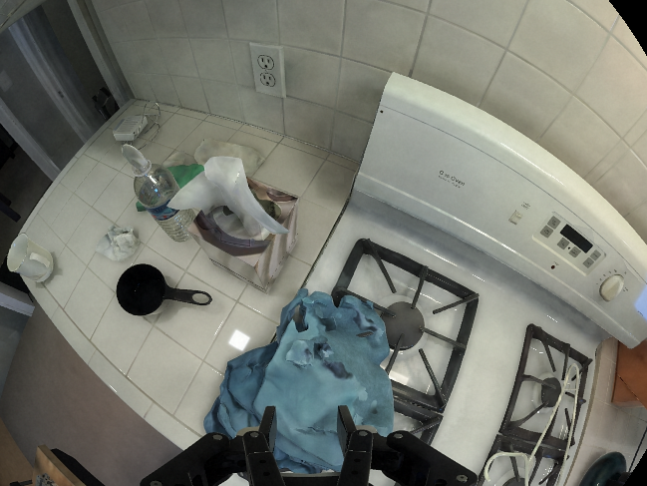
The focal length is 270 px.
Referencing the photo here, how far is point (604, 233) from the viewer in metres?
0.25

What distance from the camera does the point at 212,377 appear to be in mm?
360

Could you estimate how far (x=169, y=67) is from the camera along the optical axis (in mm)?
496

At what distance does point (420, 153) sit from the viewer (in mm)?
324

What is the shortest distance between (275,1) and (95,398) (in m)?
1.86

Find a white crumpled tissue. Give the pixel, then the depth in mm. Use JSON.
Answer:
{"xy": [123, 245], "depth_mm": 412}

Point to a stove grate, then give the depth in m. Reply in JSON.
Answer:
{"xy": [409, 409], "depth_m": 0.361}

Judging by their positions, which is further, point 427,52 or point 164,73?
point 164,73

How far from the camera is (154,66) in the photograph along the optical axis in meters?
0.50

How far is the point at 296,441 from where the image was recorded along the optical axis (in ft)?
0.87

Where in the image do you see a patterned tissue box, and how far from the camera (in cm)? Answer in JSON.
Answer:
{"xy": [221, 229], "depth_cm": 32.4}

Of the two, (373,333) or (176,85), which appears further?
(176,85)

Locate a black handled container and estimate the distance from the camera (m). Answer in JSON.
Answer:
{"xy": [138, 295], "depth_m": 0.400}

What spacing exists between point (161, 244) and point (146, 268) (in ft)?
0.23

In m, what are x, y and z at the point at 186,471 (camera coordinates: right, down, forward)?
(-0.055, 0.095, 0.075)

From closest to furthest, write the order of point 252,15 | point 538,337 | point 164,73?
point 252,15, point 538,337, point 164,73

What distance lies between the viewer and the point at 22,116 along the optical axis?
0.69 metres

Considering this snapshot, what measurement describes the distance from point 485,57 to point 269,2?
0.32 m

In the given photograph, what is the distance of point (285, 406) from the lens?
0.975ft

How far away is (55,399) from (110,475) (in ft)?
1.98

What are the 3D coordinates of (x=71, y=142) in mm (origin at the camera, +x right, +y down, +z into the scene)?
(-1551, -658, 1105)
